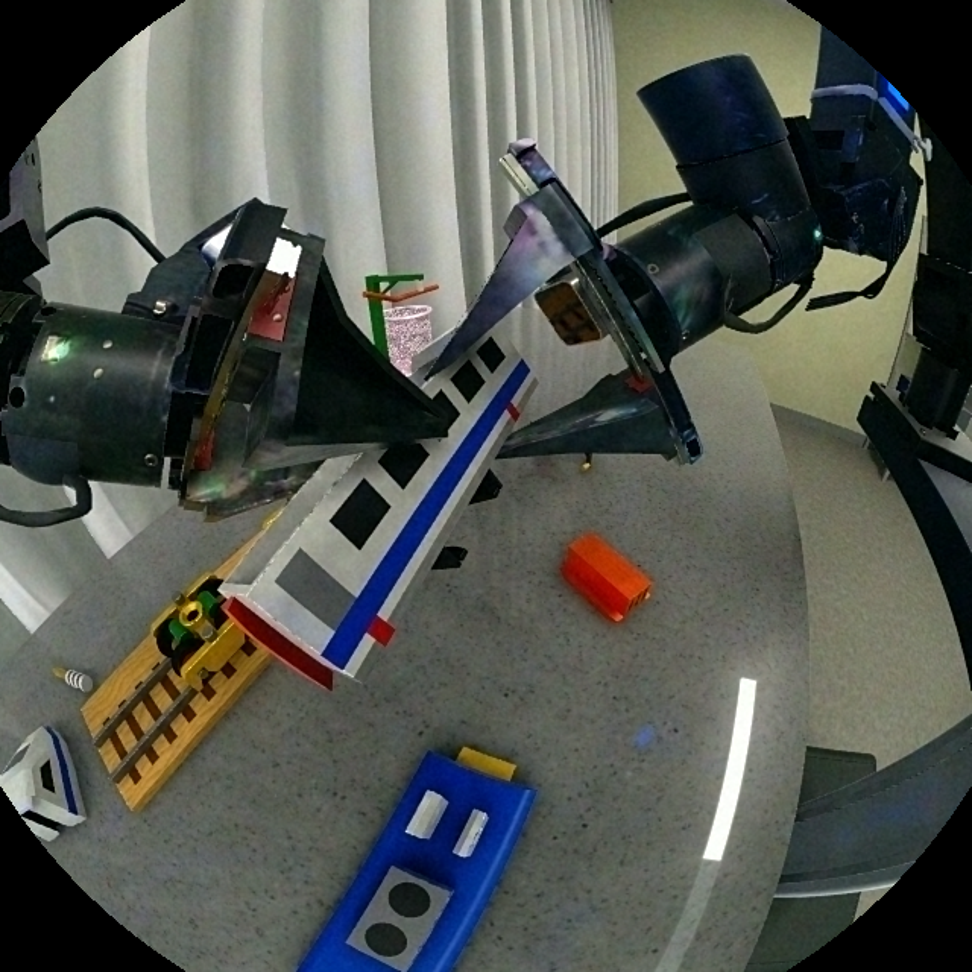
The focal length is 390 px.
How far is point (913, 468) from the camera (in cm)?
17.8
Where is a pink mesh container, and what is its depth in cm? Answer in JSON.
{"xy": [407, 374], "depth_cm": 59.6}
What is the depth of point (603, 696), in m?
0.20
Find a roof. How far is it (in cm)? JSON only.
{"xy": [442, 840], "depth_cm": 12.9}
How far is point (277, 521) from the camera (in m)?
0.15
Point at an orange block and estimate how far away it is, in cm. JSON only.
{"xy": [605, 585], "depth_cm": 24.6}
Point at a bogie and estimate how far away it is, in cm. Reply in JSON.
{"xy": [181, 617], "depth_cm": 19.2}
